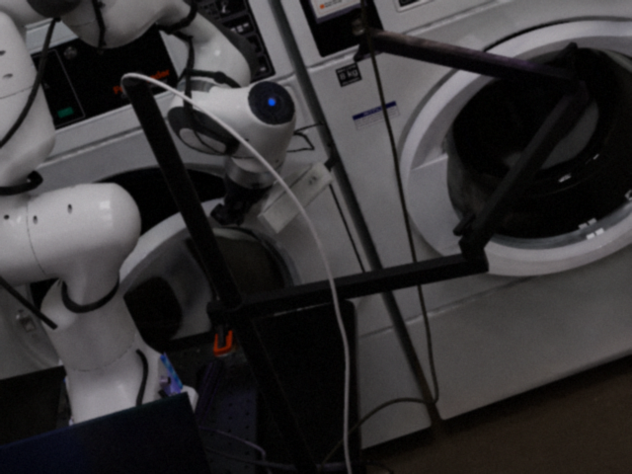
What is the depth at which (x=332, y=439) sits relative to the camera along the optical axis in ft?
8.66

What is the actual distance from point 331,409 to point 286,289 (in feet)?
1.40

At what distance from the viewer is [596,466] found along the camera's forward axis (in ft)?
11.37

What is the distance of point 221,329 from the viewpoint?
2.83 meters

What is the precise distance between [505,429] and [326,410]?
98.2 cm

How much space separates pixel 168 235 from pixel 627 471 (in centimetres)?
98.1

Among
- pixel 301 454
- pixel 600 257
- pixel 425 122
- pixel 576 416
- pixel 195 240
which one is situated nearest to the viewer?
pixel 195 240

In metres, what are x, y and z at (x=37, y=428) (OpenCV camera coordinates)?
(-0.406, 0.278, 2.843)

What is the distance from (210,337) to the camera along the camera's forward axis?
2877mm

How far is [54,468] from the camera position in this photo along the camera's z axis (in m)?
2.27

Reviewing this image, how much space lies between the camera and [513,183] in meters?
2.28

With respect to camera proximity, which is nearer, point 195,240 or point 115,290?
point 195,240

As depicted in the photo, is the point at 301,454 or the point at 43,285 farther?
the point at 43,285

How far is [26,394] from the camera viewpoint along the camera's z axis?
2.91 meters

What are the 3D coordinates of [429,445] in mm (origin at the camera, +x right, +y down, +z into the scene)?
(210, 388, 3630)

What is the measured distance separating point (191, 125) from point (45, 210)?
328 mm

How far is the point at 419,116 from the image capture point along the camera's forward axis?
3.16 metres

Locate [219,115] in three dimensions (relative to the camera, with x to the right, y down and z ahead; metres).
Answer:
(-0.135, -0.171, 2.732)

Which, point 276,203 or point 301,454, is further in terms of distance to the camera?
point 276,203

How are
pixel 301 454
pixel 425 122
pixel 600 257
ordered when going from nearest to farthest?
pixel 301 454, pixel 425 122, pixel 600 257

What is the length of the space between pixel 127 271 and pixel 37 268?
0.50m

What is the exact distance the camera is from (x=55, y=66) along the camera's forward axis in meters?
3.04

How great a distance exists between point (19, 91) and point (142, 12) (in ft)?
0.87
